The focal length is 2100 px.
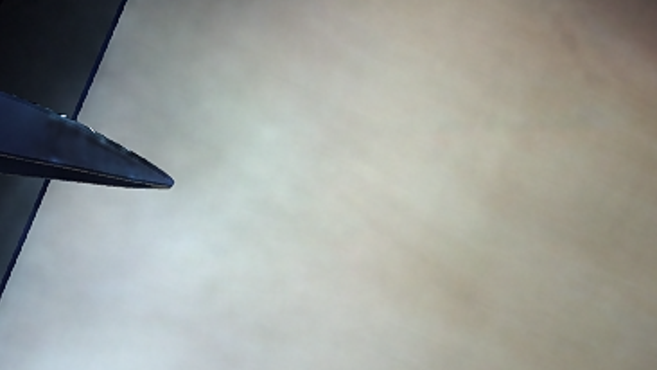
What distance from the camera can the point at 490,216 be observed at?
0.470m

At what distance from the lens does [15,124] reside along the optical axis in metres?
0.328

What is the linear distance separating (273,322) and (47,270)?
0.169ft

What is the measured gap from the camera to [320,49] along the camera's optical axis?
0.474 m

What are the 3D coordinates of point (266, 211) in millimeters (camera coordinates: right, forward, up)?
(-14, 470, -6)

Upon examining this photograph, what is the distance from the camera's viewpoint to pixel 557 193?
1.543 ft

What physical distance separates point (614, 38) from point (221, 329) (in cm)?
11.0

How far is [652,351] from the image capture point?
0.466 metres

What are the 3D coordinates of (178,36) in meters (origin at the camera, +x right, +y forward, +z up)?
(-0.034, 0.474, 0.033)

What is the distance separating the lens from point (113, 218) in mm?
469

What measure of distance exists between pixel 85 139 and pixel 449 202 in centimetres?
15.3

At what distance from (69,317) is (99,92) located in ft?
0.166

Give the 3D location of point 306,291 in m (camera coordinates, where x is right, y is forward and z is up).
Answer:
(-0.005, 0.467, -0.024)

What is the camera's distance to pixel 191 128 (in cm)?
47.2

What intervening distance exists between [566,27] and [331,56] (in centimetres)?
5.4

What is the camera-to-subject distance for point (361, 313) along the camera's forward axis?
1.532ft

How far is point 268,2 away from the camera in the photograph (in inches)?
18.71

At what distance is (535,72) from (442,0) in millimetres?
27
